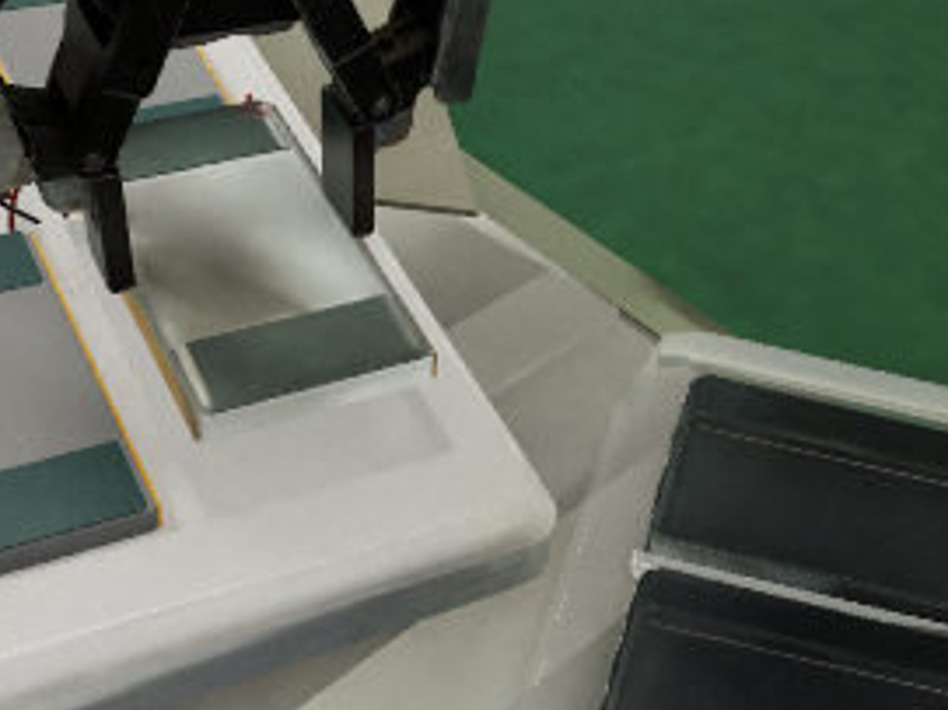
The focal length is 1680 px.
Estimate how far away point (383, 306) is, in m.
0.438
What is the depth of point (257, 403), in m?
0.410
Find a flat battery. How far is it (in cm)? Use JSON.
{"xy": [292, 288], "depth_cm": 43.9}
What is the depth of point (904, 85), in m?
0.659
